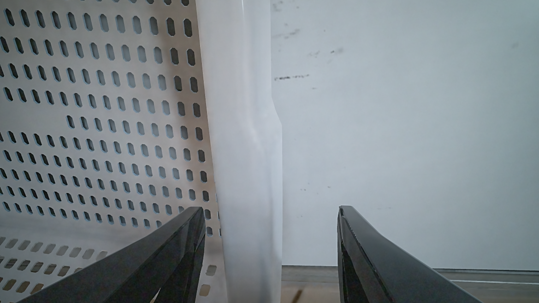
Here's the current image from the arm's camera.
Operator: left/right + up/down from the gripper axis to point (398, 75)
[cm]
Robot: Right by 6.6 centimetres / up by 4.3 centimetres.
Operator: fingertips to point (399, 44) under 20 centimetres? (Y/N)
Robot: Y.
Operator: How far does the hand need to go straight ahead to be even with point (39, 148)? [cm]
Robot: 9.1 centimetres.
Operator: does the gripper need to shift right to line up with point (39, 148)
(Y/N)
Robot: N.
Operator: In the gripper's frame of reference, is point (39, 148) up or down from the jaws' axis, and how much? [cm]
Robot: Down by 1.5 centimetres.
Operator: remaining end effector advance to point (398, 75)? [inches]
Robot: 2.7 inches.
